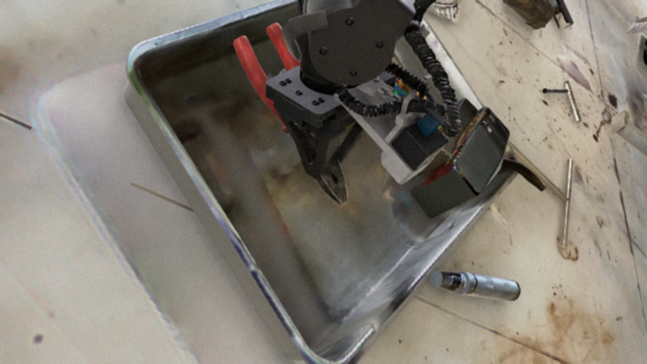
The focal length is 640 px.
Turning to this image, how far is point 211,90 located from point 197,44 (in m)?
0.052

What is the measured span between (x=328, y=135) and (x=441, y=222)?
0.306 metres

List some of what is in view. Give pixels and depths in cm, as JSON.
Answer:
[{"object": "shiny blue-grey cylinder", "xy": [474, 288], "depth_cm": 74.7}]

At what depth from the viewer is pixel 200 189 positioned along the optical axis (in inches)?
20.85

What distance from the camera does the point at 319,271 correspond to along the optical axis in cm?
64.0

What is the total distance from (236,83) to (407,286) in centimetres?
27.2

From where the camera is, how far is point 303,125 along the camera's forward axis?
1.712ft

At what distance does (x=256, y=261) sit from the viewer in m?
0.597

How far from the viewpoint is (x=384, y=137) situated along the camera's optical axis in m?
0.509

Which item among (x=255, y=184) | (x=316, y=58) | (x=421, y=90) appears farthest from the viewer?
(x=255, y=184)

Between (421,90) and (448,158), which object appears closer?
(421,90)

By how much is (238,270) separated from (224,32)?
23.8 centimetres

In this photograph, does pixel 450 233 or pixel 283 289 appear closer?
pixel 283 289

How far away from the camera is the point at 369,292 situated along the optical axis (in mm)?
664

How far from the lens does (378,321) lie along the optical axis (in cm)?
59.6

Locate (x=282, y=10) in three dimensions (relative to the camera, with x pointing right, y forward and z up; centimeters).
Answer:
(-4.4, 69.3, 18.5)

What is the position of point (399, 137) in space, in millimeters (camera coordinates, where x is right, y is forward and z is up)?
(59, 498, 34)

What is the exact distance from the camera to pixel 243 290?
1.860 feet
